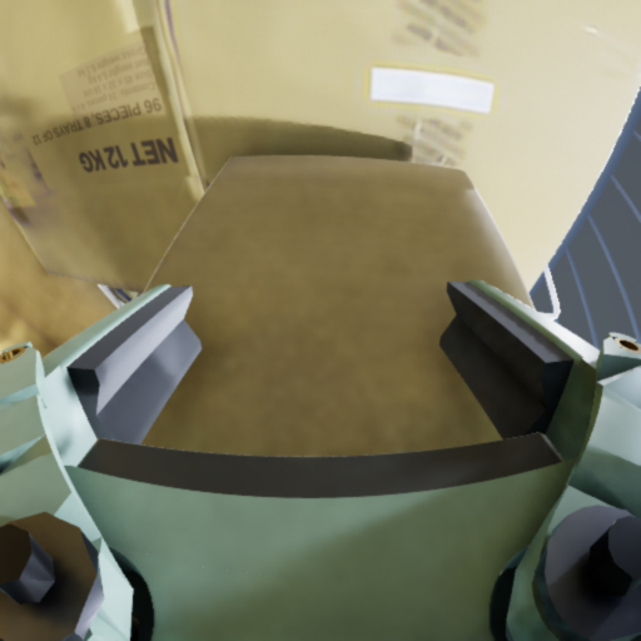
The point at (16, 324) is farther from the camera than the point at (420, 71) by 0.211 metres.
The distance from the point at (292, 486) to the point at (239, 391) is 0.078 metres.
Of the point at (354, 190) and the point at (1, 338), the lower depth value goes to the point at (354, 190).
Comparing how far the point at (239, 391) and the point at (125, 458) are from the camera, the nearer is the point at (125, 458).
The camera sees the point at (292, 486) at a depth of 0.025 metres.
